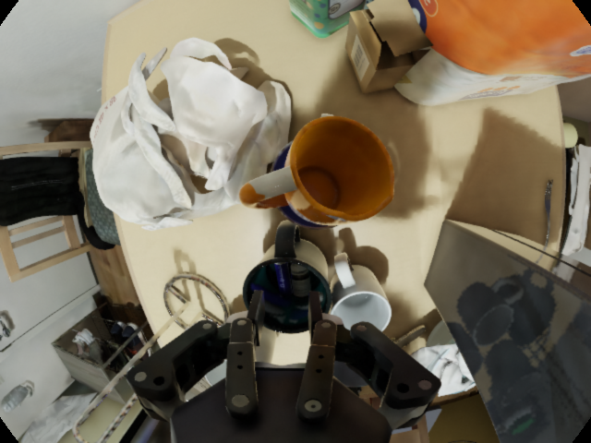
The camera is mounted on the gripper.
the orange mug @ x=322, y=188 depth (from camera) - 25.9 centimetres
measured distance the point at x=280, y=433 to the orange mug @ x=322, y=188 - 22.8 centimetres
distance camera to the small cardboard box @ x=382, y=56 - 18.9 centimetres
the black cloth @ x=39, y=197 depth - 51.8 centimetres
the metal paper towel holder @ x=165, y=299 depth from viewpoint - 39.2 centimetres
